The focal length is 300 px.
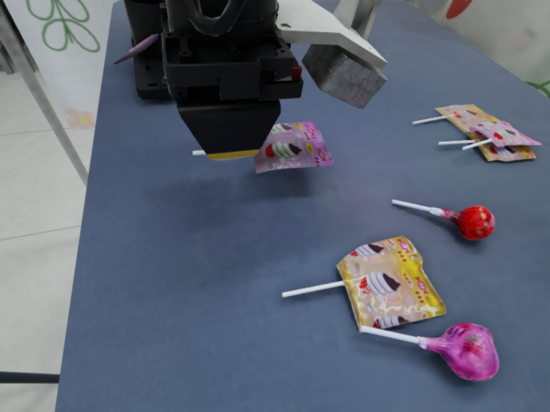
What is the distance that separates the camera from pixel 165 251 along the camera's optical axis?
0.219 metres

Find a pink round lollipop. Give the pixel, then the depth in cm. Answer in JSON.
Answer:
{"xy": [471, 356], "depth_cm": 16.5}

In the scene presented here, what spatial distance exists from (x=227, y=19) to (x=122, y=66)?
341 millimetres

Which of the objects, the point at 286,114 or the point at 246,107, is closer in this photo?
the point at 246,107

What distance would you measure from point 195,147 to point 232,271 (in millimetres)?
139

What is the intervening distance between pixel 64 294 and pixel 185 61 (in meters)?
1.047

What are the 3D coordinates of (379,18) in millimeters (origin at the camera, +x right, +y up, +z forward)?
(198, 356, 571)

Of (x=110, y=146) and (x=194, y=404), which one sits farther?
(x=110, y=146)

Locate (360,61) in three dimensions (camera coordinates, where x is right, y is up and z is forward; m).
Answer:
(0.051, 0.086, 0.179)

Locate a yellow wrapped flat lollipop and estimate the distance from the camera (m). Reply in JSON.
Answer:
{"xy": [382, 292], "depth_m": 0.204}

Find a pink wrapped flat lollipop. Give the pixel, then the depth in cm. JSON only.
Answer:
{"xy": [300, 153], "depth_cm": 23.7}

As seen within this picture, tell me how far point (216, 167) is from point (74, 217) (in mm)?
1068

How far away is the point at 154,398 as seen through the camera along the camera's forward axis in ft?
0.534

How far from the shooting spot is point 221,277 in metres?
0.210

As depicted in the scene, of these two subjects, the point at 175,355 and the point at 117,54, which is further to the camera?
the point at 117,54

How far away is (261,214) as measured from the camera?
0.249 m

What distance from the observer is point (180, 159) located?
0.281 metres

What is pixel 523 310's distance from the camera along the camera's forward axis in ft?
0.704

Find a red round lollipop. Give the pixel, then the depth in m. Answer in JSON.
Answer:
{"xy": [483, 221], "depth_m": 0.231}

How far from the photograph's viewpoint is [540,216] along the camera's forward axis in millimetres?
276

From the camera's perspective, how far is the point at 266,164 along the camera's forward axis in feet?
0.756
